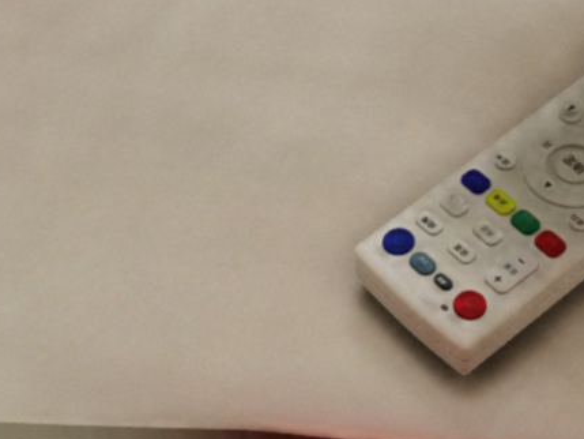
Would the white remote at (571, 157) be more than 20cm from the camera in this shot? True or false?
True.
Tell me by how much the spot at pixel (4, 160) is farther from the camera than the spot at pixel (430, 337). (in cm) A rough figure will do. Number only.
7
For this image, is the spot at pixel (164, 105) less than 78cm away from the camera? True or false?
True.
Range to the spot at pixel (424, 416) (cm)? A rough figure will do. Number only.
42
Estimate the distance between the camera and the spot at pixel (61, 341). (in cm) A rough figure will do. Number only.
44
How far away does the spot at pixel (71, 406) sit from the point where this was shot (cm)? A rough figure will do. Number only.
43
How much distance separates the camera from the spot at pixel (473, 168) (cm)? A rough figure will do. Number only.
45
